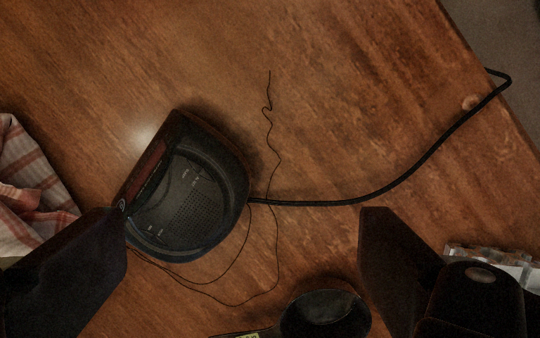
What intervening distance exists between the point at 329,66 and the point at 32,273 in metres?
0.294

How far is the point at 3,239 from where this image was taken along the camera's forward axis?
0.964 feet

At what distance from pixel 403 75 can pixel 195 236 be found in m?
0.237

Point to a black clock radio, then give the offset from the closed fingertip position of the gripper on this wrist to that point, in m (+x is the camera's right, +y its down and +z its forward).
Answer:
(196,213), offset (-0.056, 0.021, 0.194)

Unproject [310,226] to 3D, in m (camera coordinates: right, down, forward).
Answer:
(0.042, 0.059, 0.362)

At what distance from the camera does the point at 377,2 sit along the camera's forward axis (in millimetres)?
303

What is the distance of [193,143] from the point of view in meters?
0.295

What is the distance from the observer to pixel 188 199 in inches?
11.87

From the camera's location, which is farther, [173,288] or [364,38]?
[173,288]

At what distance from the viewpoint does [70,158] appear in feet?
1.156

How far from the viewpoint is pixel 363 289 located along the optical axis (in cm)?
37.9

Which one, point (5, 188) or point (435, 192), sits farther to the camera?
point (435, 192)

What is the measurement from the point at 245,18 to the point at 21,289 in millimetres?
292

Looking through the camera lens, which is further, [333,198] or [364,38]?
[333,198]

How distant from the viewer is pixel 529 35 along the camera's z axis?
3.408ft

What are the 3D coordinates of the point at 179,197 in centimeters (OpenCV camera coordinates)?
(-7.8, 2.5, 30.1)

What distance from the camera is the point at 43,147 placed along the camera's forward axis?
35.0 cm

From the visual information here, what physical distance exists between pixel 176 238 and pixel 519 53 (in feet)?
3.904
